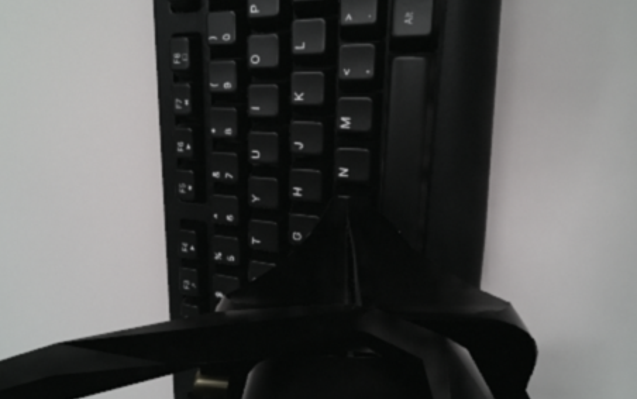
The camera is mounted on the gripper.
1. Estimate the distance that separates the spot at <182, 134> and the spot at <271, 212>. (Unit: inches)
roughly 2.1 inches
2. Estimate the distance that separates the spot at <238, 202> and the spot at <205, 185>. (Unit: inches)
roughly 0.9 inches
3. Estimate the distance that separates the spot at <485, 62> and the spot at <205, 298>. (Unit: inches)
roughly 6.4 inches
